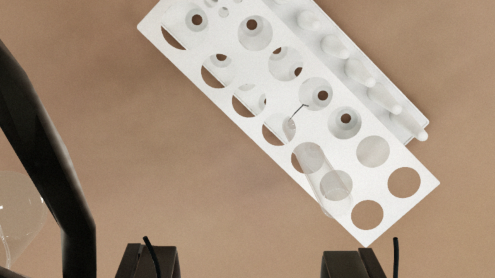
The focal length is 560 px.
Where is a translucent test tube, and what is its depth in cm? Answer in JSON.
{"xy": [327, 196], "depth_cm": 33.6}
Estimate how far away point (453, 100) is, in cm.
47.4
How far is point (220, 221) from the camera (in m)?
0.51
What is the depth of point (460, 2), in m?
0.45
